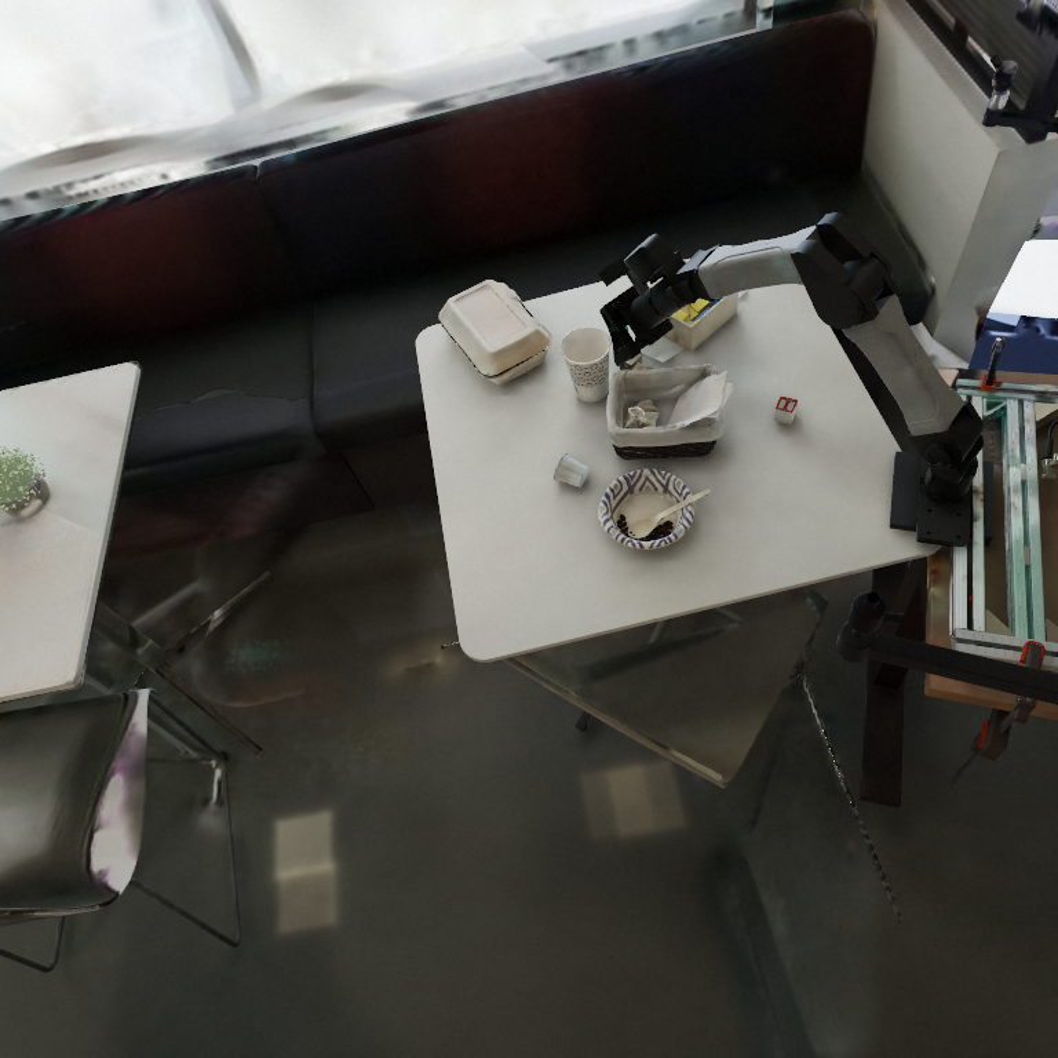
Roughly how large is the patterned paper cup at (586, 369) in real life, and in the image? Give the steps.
Physical size ≈ 13.1 cm
Edge pixels: (586, 326), (586, 400)
Apparent size = 400 - 326 = 74 px
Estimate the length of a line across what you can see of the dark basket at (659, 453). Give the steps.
Physical size ≈ 16.3 cm
Edge pixels: (615, 453), (713, 448)
Apparent size = √((713 - 615)² + (453 - 448)²) = 98 px
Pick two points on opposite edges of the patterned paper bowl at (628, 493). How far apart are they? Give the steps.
Physical size ≈ 15.1 cm
Edge pixels: (603, 494), (691, 523)
Apparent size = √((691 - 603)² + (523 - 494)²) = 93 px
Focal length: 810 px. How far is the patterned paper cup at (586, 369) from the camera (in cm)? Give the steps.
Depth = focal length × physical size / apparent size = 810 × 13.1 / 74 = 143.4 cm
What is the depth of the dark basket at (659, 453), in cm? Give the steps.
Depth = focal length × physical size / apparent size = 810 × 16.3 / 98 = 134.7 cm
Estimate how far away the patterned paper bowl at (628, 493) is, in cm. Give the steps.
Depth = focal length × physical size / apparent size = 810 × 15.1 / 93 = 131.5 cm
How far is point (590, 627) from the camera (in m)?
1.236
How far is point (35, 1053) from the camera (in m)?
1.743
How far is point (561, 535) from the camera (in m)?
1.335
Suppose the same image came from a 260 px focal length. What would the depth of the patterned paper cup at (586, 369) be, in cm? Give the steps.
Depth = focal length × physical size / apparent size = 260 × 13.1 / 74 = 46.0 cm
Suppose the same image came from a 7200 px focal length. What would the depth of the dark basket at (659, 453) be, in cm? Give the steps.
Depth = focal length × physical size / apparent size = 7200 × 16.3 / 98 = 1197.6 cm
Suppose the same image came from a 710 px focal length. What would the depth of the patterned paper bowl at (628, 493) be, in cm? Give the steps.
Depth = focal length × physical size / apparent size = 710 × 15.1 / 93 = 115.3 cm
